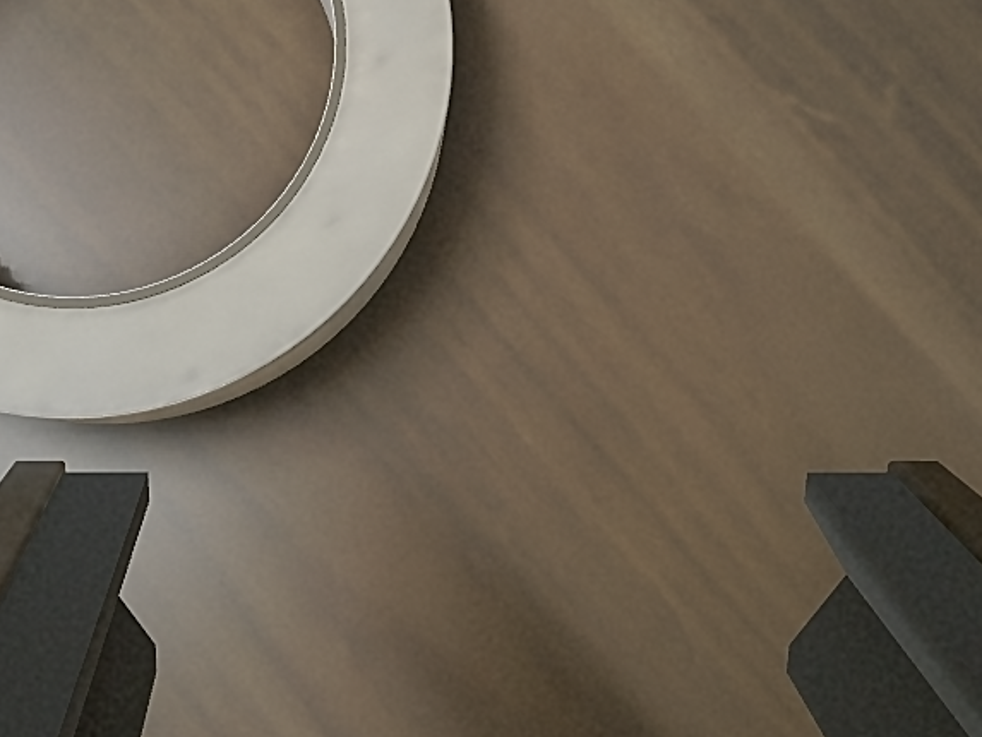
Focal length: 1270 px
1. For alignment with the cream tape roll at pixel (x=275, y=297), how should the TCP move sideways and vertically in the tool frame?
Left 0.022 m; up 0.002 m.
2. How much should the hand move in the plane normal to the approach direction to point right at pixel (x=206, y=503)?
Left 0.034 m; down 0.036 m.
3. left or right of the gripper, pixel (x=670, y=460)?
Right.
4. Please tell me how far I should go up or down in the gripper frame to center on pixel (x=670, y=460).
Down 0.029 m.
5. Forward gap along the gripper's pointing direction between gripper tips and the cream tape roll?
0.071 m.
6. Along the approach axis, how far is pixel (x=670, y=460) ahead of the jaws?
0.082 m.
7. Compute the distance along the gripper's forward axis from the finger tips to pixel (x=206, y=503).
0.082 m.
